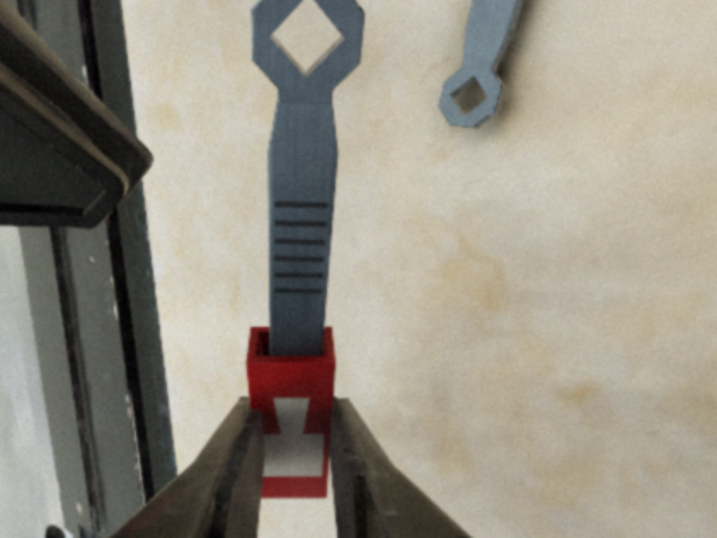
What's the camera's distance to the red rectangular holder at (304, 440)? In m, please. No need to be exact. 0.12 metres.
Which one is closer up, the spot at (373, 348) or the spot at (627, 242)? The spot at (627, 242).
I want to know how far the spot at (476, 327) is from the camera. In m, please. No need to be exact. 0.15 metres.
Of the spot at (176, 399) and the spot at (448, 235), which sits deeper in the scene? The spot at (176, 399).
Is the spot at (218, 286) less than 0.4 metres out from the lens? Yep.
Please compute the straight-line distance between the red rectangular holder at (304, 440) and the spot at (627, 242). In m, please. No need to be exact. 0.10 metres.
